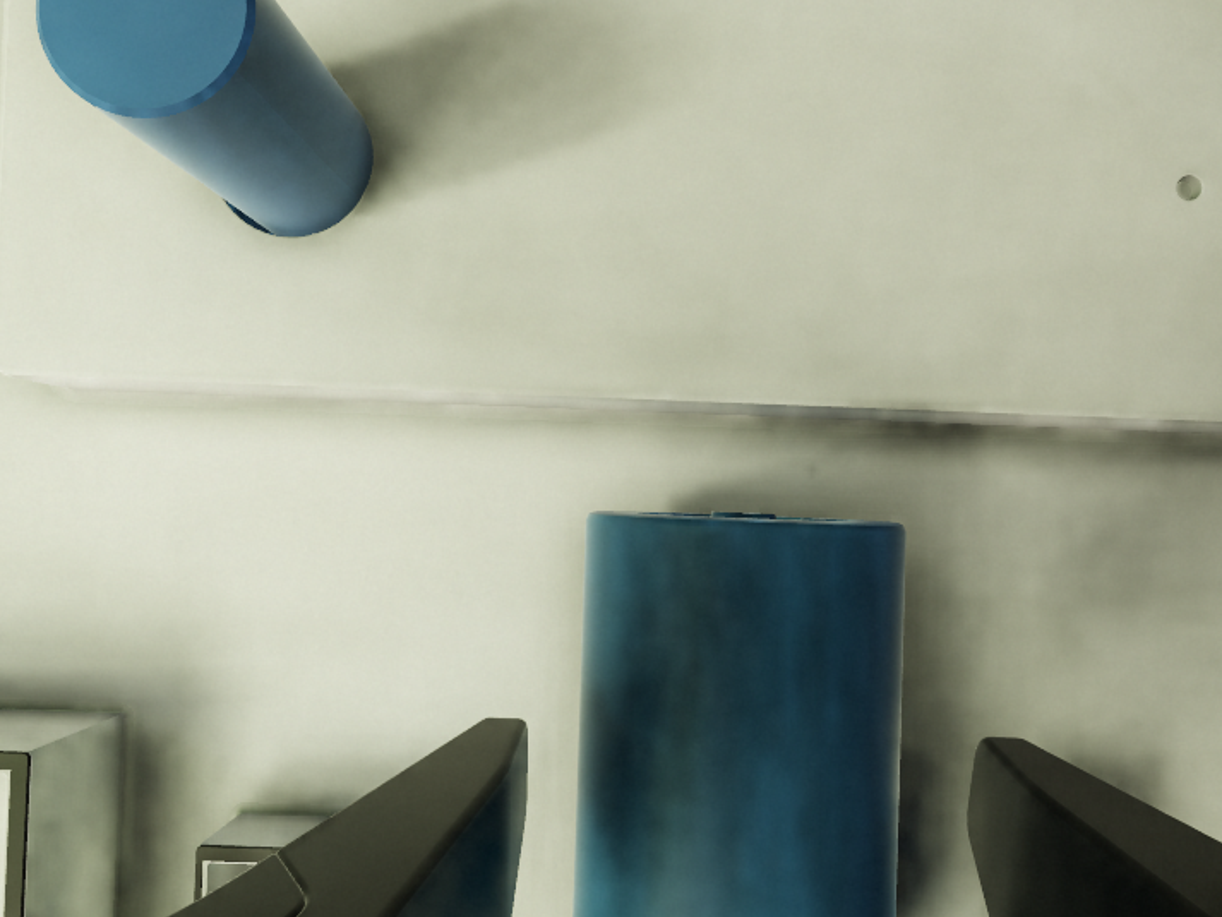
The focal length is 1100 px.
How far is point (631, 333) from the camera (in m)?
0.117
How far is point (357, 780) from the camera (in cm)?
13.0
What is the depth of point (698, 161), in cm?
11.7
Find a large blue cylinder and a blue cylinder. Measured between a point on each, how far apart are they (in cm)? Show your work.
Large blue cylinder: at (713, 887), depth ~ 9.8 cm
Blue cylinder: at (182, 23), depth ~ 8.1 cm
Gap across the image ~ 8.1 cm
Depth gap = 9.8 - 8.1 = 1.7 cm
Straight-line distance = sqrt(gap across the image**2 + depth gap**2) = sqrt(8.1**2 + 1.7**2) = 8.3 cm
